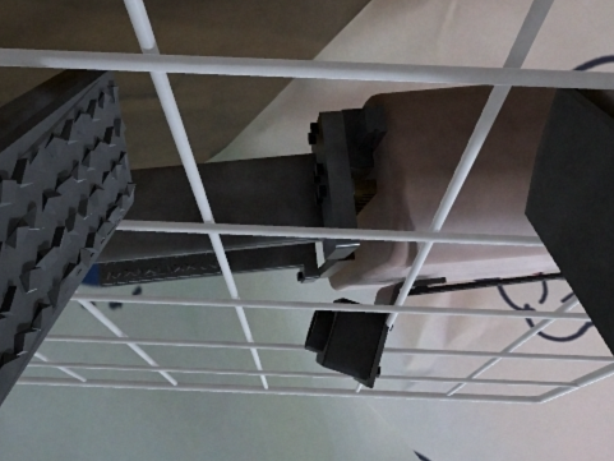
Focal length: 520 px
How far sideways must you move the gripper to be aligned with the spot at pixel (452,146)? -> 3 centimetres to the right
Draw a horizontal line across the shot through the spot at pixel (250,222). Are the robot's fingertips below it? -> No
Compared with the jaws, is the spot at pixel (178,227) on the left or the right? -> Left
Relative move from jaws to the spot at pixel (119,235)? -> 6 centimetres to the left / 5 centimetres down / 4 centimetres forward
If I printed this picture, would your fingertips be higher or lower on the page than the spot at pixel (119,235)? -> Higher
